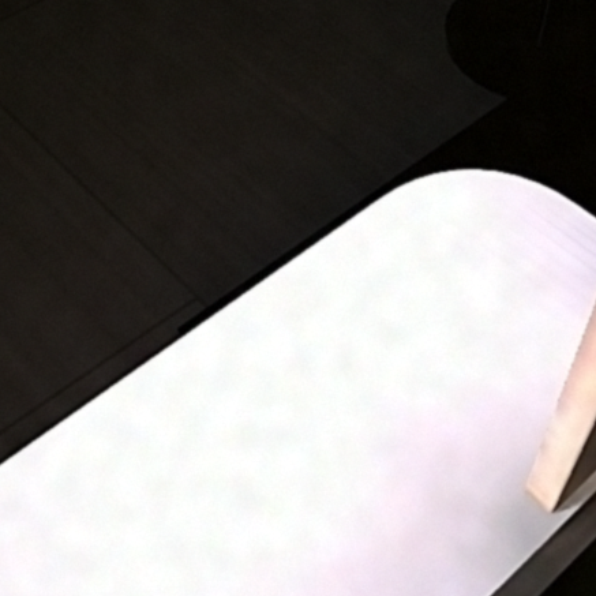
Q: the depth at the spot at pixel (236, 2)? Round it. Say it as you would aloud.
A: One hundred twenty-six centimetres.
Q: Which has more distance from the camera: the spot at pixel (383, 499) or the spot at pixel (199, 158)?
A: The spot at pixel (199, 158).
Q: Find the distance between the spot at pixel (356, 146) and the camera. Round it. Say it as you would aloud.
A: One hundred eight centimetres.
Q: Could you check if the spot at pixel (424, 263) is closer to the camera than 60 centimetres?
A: Yes.
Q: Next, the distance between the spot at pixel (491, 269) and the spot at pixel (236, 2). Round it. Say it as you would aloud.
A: One hundred seven centimetres.
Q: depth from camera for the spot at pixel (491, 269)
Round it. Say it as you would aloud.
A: Twenty-seven centimetres.
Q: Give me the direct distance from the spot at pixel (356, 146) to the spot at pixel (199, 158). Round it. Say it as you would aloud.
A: Nineteen centimetres.
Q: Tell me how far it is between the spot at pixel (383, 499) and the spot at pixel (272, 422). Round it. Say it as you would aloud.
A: Four centimetres.
